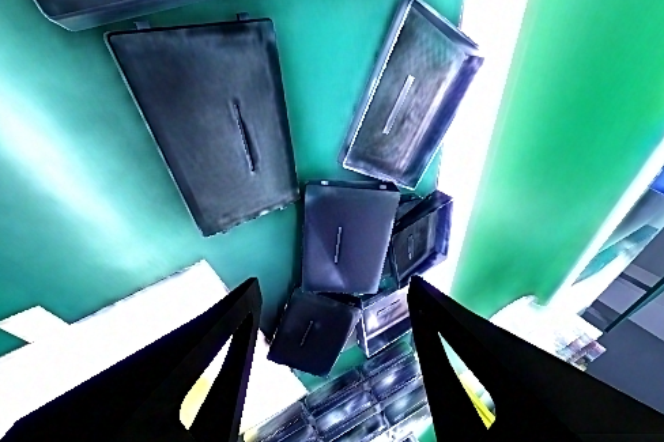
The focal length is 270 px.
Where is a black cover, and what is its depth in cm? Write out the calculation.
Pixel: (206, 117)
Edges: (152, 138), (282, 83)
Size in pixels = sqrt((282 - 152)**2 + (138 - 83)**2) = 141 px
True size ~ 5.6 cm
Depth = focal length * true size / size in pixels = 270 * 5.6 / 141 = 10.7 cm
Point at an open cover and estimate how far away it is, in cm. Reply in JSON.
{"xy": [397, 139], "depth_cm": 16.6}
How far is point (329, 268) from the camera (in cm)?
18.2
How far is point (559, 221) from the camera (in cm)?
37.4
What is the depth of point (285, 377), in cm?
28.1
